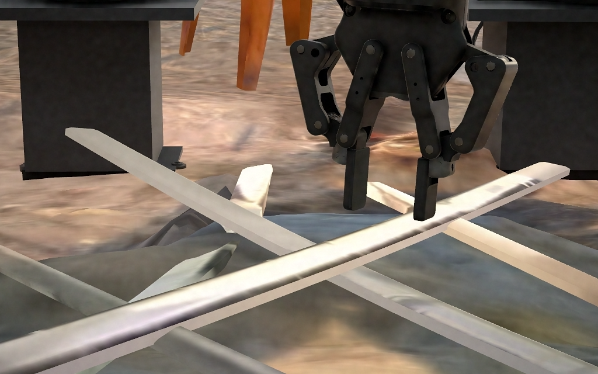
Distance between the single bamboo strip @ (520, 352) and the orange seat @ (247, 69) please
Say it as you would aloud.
One thousand three hundred seventeen millimetres.
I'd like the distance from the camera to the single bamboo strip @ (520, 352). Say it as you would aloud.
Five hundred five millimetres.
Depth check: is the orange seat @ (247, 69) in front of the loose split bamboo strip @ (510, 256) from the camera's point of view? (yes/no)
No.
